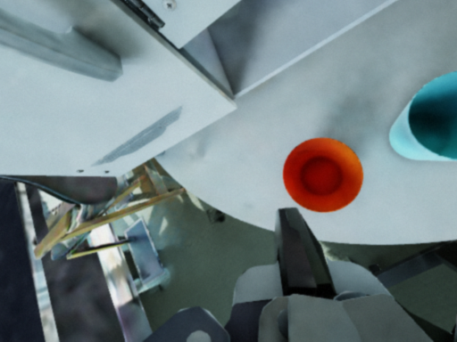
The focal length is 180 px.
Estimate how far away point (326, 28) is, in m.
0.202
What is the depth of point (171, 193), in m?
1.120
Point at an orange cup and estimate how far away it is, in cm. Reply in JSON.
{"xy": [311, 172], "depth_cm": 26.3}
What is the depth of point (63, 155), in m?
0.210
